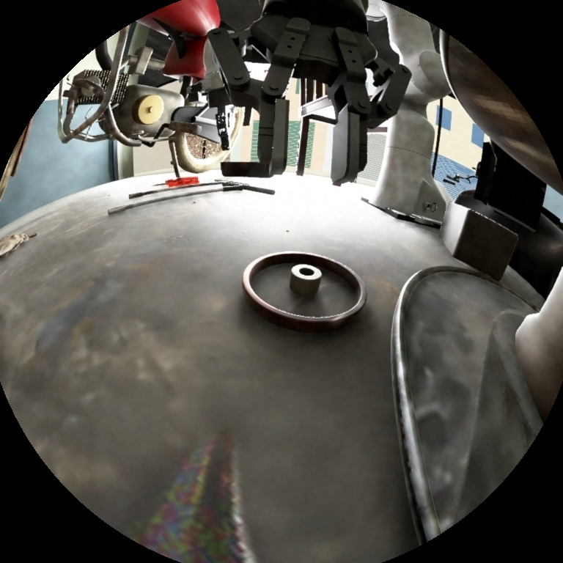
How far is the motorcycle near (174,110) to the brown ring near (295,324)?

898 millimeters

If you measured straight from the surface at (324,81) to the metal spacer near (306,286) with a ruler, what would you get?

130 millimeters

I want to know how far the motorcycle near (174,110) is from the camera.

516 millimeters

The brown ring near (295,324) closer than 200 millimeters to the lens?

yes

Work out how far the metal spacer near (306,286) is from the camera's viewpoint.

106 millimeters

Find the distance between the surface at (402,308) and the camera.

72 millimeters

